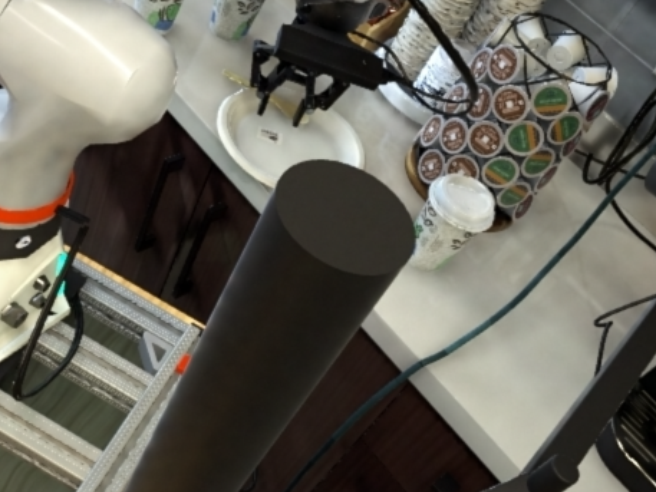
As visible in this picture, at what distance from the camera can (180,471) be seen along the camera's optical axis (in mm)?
180

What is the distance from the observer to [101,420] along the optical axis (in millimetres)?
855

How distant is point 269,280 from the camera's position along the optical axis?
134mm

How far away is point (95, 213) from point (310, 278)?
139.0 centimetres

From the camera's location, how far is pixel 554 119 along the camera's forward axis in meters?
1.060

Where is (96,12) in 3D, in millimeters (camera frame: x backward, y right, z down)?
(-608, -178, -179)

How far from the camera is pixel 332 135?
1217mm

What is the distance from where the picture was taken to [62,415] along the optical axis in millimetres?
841

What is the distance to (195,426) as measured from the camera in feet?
0.551

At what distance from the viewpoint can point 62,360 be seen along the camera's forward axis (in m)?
0.853

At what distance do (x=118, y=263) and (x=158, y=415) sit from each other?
656 millimetres

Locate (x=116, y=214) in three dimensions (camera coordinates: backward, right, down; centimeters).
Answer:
(-140.2, -37.4, -5.5)

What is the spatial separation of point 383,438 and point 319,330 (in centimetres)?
101.5

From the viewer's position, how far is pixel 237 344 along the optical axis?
0.147m

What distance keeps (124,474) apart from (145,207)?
0.621 m

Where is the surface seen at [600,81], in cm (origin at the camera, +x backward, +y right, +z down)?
(-111.2, 36.3, -22.2)
